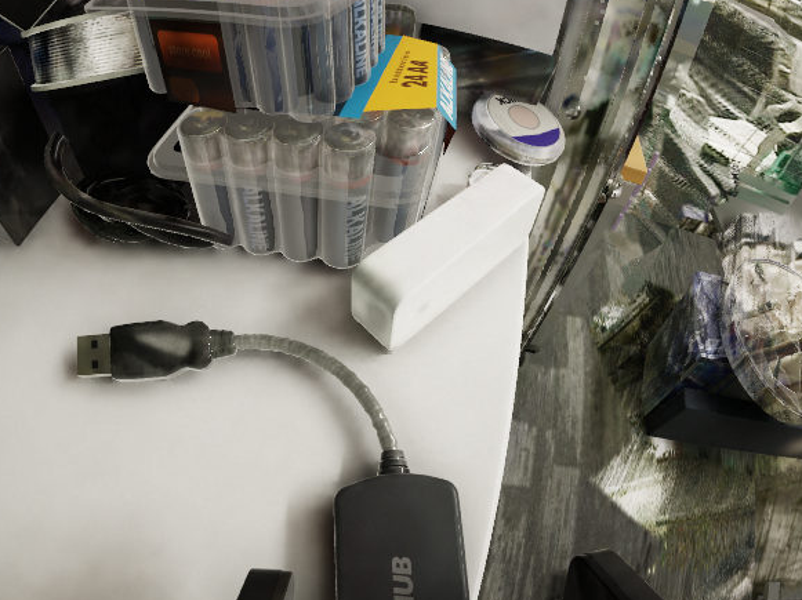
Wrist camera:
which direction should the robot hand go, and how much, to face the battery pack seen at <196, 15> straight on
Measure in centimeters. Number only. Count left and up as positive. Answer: 5.0, 11.8
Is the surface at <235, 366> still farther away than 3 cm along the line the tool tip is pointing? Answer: yes
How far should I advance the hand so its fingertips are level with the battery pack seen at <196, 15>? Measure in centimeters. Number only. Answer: 1.4
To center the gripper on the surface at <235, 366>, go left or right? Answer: left
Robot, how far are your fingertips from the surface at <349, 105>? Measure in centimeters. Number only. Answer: 11.7
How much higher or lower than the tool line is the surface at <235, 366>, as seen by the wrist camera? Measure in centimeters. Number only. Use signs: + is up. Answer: 3.5
